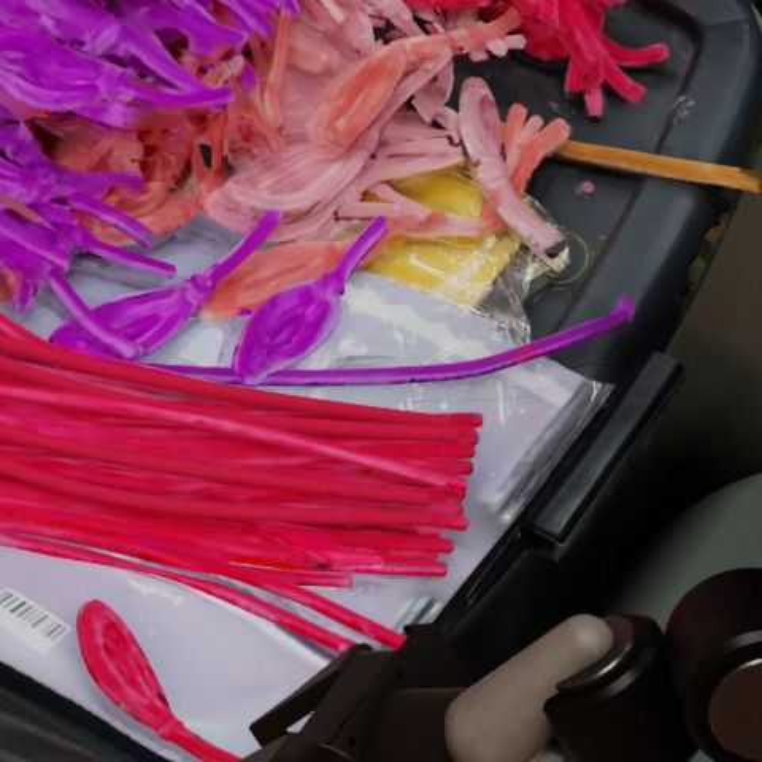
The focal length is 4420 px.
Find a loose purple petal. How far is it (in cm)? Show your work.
Pixel: (280, 345)
Edges: (299, 282), (334, 329)
Size in the image = √((334 - 299)² + (329 - 282)²) = 59 px
Real size ≈ 2.9 cm
Depth = focal length × real size / size in the image = 4420 × 2.9 / 59 = 217.3 cm
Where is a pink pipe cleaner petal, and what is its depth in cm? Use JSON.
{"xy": [121, 667], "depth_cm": 192.2}
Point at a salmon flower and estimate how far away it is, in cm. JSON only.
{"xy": [381, 65], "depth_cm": 206.8}
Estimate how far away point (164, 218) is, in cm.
207.4
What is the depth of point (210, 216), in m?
2.057
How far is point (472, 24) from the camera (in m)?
2.097
